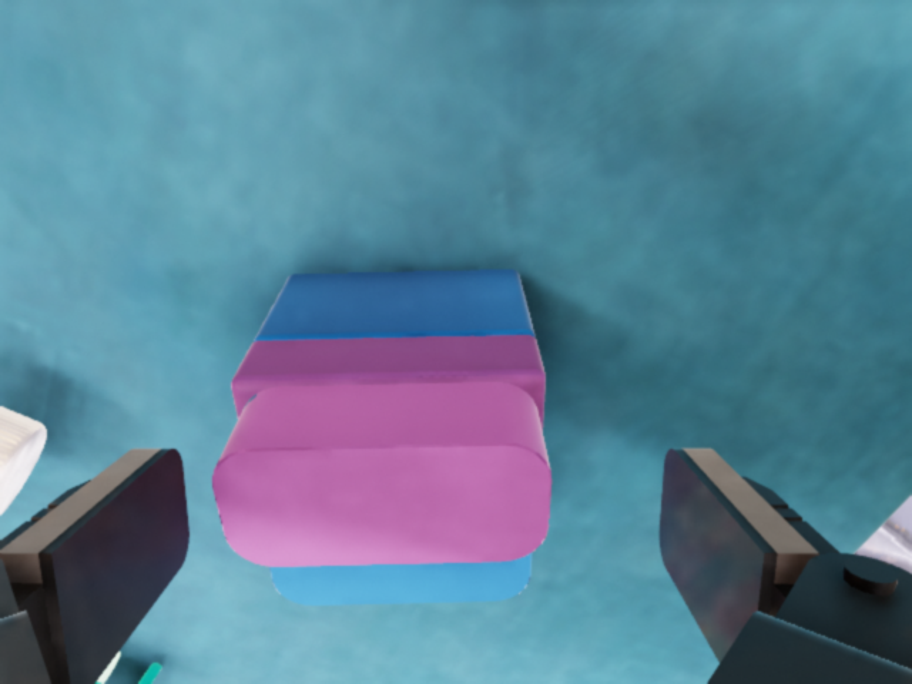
Prompt: Which side would I find the blue block seen at (392,304) on relative to my fingers, left or right?
Response: left

Prompt: Please say if the spot at pixel (664,57) is on the left or right of the tool.
Response: right

Prompt: find the forward offset of the blue block seen at (392,304) from the fingertips along the approach axis
I need it in centimeters.
Response: 4.9

Prompt: wrist cam: the blue block seen at (392,304) above or below the jaws' center line, how far
I need it in centimeters. Use signs: + is up.
Response: 2.6

Prompt: What two moves in the plane at right angles to the fingers would put the TCP in line with the spot at pixel (50,205) in centimeters? Positive means right and up.
Response: (-10.2, 5.0)

Prompt: What's the z-distance of the spot at pixel (664,57) from the camera in centimeters?
Response: 15.8

